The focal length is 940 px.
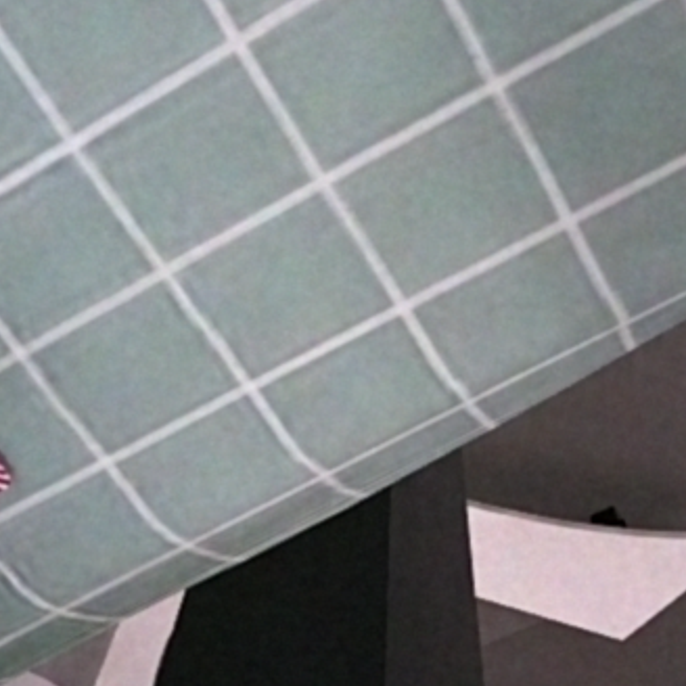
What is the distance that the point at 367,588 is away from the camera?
513 millimetres

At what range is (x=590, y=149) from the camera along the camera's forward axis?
0.220m

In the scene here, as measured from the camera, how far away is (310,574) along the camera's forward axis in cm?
54.9

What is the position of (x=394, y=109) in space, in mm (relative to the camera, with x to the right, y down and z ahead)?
(12, -55, 219)

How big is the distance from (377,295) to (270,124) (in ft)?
0.166

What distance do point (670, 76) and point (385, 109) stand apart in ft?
0.218

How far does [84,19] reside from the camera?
0.214 metres

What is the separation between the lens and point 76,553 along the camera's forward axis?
281 mm

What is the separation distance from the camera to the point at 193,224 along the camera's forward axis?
0.235 meters

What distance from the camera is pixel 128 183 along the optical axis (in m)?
0.231

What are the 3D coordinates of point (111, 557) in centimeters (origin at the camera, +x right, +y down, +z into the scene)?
(-6.6, 6.1, 28.3)

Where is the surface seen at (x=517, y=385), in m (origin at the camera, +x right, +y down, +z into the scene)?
(0.049, 0.012, 0.260)

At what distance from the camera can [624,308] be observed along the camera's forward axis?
0.241 metres

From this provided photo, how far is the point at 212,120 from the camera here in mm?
223
